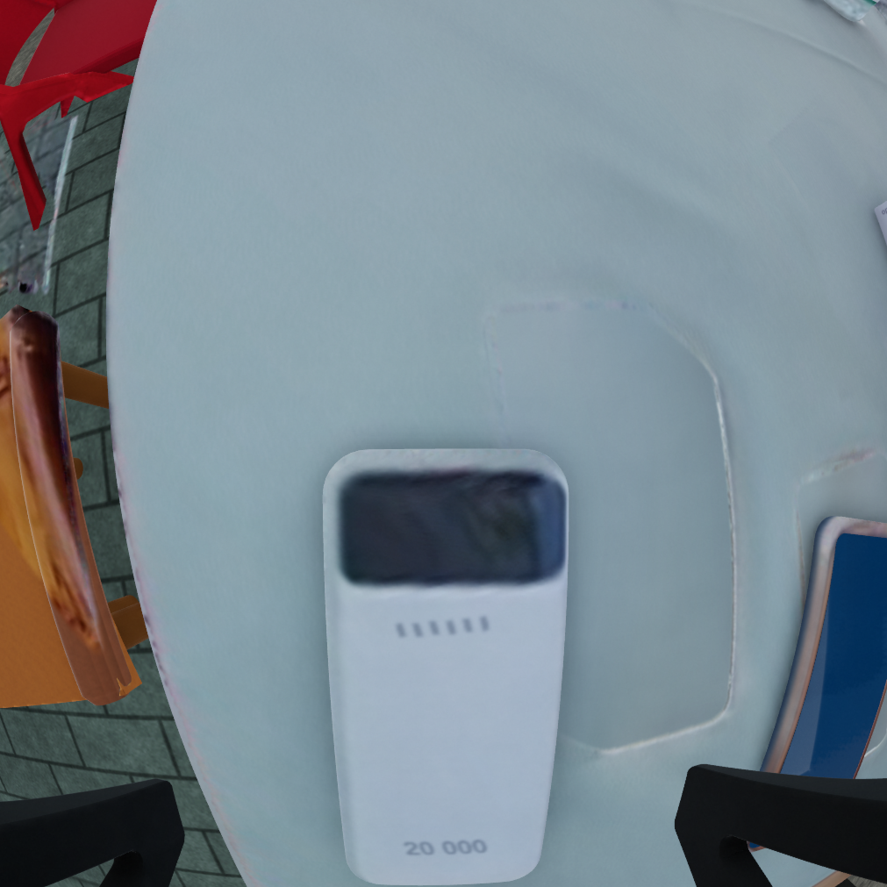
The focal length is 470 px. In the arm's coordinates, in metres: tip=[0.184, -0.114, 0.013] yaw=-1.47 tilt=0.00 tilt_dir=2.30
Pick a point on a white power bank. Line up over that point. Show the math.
White power bank: pixel (477, 532)
Going straight down, the gripper lands at: (426, 684)
Error right in the picture ≈ 0.013 m
Error up in the picture ≈ 0.044 m
Picture right, in the arm's axes = (cos(yaw), sin(yaw)) = (cos(-1.47), sin(-1.47)) = (0.101, -0.995)
Picture up, in the arm's axes = (-sin(yaw), cos(yaw)) = (0.995, 0.101)
Move = error right · picture right + error up · picture up = 0.013 · (0.101, -0.995) + 0.044 · (0.995, 0.101) = (0.045, -0.008) m
New position = tip + move = (0.184, -0.114) + (0.045, -0.008) = (0.229, -0.122) m
Length of the move = √(0.045² + (-0.008)²) = 0.046 m
Lined up to begin with (within 0.02 m)? 0.046 ≥ 0.02, so no
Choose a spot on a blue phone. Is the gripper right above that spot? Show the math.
Blue phone: pixel (861, 638)
Going straight down, the gripper lands at: (426, 684)
Error right in the picture ≈ 0.204 m
Error up in the picture ≈ -0.013 m (measured in the arm's xy plane; from this camera angle, the point appears above the landing spot)
Picture right, in the arm's axes = (cos(yaw), sin(yaw)) = (cos(-1.47), sin(-1.47)) = (0.101, -0.995)
Picture up, in the arm's axes = (-sin(yaw), cos(yaw)) = (0.995, 0.101)
Move = error right · picture right + error up · picture up = 0.204 · (0.101, -0.995) + (-0.013) · (0.995, 0.101) = (0.008, -0.204) m
New position = tip + move = (0.184, -0.114) + (0.008, -0.204) = (0.192, -0.318) m
Length of the move = √(0.008² + (-0.204)²) = 0.204 m
Lined up (within 0.02 m)? 0.204 ≥ 0.02, so no
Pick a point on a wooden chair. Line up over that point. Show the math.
Wooden chair: pixel (39, 614)
Going straight down, the gripper lands at: (426, 684)
Error right in the picture ≈ -0.350 m
Error up in the picture ≈ -0.055 m (measured in the arm's xy plane; from this camera angle, the point appears above the landing spot)
Picture right, in the arm's axes = (cos(yaw), sin(yaw)) = (cos(-1.47), sin(-1.47)) = (0.101, -0.995)
Picture up, in the arm's axes = (-sin(yaw), cos(yaw)) = (0.995, 0.101)
Move = error right · picture right + error up · picture up = -0.350 · (0.101, -0.995) + (-0.055) · (0.995, 0.101) = (-0.090, 0.343) m
New position = tip + move = (0.184, -0.114) + (-0.090, 0.343) = (0.094, 0.229) m
Length of the move = √((-0.090)² + 0.343²) = 0.355 m
Lined up to begin with (within 0.02 m)? 0.355 ≥ 0.02, so no
